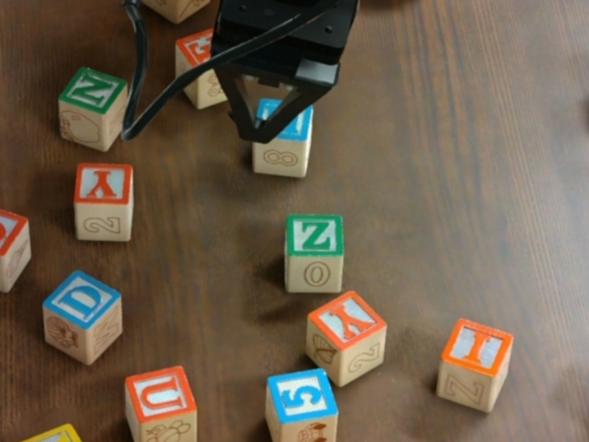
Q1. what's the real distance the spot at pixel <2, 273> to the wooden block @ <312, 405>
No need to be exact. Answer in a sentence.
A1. The Euclidean distance from the spot at pixel <2, 273> to the wooden block @ <312, 405> measures 19 cm.

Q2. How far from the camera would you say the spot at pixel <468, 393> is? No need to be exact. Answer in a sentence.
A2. Measured from the camera, the spot at pixel <468, 393> is 113 cm away.

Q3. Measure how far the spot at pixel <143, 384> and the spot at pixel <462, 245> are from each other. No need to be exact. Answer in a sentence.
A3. Going straight from the spot at pixel <143, 384> to the spot at pixel <462, 245> covers 21 cm.

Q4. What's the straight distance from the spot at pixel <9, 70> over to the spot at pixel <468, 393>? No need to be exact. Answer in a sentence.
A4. The spot at pixel <9, 70> and the spot at pixel <468, 393> are 35 cm apart.

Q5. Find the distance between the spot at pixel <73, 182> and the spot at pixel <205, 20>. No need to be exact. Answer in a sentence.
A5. The actual distance between the spot at pixel <73, 182> and the spot at pixel <205, 20> is close to 15 cm.

